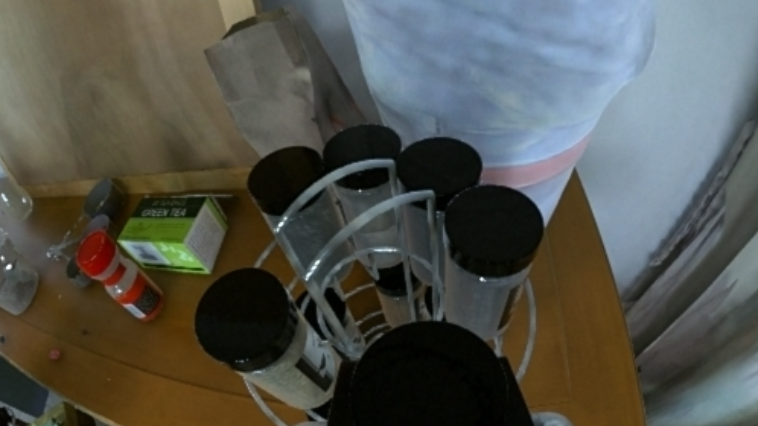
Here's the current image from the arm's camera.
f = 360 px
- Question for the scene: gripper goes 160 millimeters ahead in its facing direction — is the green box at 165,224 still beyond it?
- Yep
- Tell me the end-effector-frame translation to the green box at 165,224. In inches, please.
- 12.4 inches left / 1.7 inches down / 11.1 inches forward
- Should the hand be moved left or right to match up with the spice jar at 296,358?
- Left
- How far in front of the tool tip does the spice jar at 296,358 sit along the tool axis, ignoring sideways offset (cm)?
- ~2.4 centimeters
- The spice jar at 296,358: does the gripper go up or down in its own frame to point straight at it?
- Down
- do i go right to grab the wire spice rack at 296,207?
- Nope
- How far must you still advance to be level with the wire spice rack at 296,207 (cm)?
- ~3.6 centimeters
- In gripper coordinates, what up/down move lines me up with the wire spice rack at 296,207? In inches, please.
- 2.0 inches up
